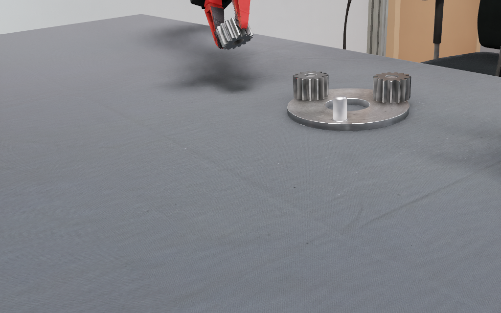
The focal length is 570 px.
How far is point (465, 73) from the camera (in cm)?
77.8
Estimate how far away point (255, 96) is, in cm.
73.3
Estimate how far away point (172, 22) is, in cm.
137.5
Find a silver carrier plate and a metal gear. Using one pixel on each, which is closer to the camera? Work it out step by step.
Silver carrier plate: pixel (316, 117), depth ≈ 61.2 cm
Metal gear: pixel (230, 30), depth ≈ 70.9 cm
Comparison: 61.2 < 70.9
Answer: silver carrier plate
